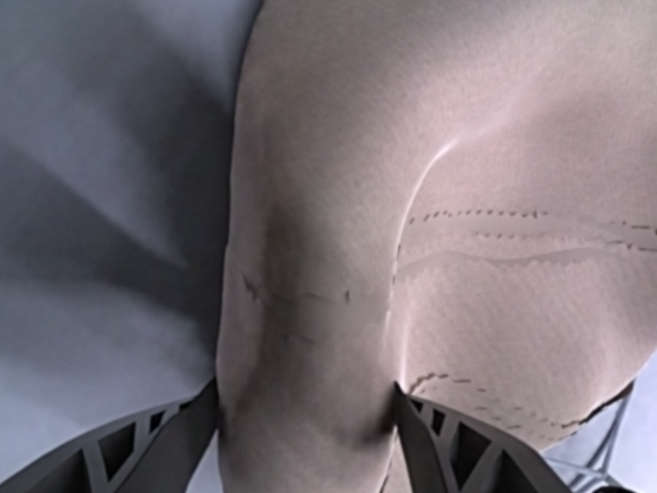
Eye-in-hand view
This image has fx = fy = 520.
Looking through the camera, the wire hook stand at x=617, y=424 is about 14 in away.
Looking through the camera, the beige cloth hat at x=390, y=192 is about 4 in away.
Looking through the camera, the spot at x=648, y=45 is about 5 in away.
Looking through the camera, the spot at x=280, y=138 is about 4 in away.
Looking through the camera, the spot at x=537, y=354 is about 7 in away.
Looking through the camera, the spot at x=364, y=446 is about 4 in away.
